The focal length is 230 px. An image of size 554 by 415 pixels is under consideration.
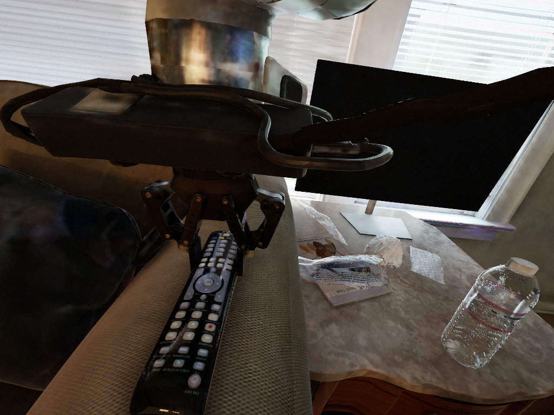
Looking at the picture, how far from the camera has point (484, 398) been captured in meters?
0.337

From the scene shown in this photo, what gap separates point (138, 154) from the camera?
0.115 meters

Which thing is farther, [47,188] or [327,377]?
[47,188]

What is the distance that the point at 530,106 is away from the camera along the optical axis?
588 millimetres

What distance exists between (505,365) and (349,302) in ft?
0.858

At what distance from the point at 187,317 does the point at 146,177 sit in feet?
1.453

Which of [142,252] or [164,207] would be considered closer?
[164,207]

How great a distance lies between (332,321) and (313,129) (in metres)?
0.422

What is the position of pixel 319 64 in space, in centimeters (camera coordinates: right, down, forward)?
(10.1, -34.1, 54.6)

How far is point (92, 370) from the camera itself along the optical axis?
19.7cm

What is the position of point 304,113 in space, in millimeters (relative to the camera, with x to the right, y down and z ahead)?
(15, -51, 123)

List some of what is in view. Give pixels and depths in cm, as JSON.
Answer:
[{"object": "clear bubble wrap", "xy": [423, 259], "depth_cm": 61.5}, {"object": "plastic wrap", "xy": [316, 216], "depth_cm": 71.6}, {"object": "clear water bottle", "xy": [494, 291], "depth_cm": 32.0}, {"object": "crumpled clear plastic packaging", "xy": [363, 268], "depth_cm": 49.4}, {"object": "black remote", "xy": [185, 337], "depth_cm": 17.9}]

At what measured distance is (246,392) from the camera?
0.188 meters

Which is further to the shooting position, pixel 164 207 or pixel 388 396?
pixel 388 396

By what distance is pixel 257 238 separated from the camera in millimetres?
239

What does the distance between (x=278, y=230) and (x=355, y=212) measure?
52.7cm

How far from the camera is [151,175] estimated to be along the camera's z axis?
537 mm

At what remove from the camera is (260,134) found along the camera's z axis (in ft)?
0.325
